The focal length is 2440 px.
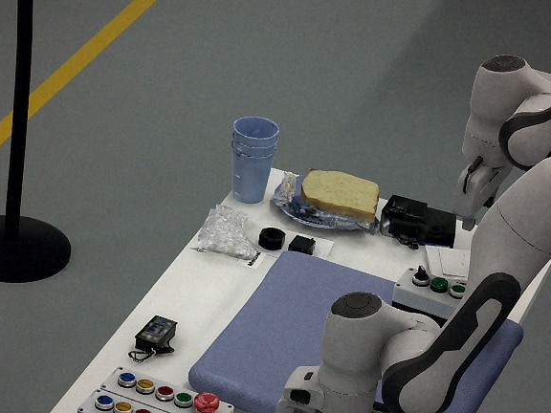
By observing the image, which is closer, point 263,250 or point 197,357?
point 197,357

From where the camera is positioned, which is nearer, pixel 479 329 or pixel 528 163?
pixel 479 329

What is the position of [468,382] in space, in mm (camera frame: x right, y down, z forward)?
(315, 288, 3975)

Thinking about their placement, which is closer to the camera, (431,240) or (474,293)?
(474,293)

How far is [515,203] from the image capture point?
10.992 ft

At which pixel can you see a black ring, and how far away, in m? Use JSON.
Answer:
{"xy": [267, 238], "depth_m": 4.328}

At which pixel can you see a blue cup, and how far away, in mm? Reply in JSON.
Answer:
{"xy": [260, 133], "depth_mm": 4469}

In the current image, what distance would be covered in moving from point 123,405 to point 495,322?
2.246ft

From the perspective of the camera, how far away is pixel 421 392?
11.090 feet

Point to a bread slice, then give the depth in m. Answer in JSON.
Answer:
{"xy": [337, 189], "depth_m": 4.430}

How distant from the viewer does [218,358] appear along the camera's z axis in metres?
3.954

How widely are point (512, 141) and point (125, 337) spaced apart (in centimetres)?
72.8

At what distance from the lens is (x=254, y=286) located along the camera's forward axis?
423.7cm

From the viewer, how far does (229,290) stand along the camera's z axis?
13.835ft

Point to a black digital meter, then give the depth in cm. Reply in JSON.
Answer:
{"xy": [150, 338], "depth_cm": 401.6}

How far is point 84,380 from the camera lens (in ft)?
12.918

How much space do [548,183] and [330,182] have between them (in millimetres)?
1157

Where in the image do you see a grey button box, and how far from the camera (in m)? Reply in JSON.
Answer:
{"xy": [121, 382], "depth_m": 3.820}

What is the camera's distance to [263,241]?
14.225 ft

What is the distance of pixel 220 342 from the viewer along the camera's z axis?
13.115 feet

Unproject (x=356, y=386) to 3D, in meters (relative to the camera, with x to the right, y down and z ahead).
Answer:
(0.115, 0.257, 3.477)

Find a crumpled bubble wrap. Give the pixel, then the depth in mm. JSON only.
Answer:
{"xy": [227, 228], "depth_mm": 4325}

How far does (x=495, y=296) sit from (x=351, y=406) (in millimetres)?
290
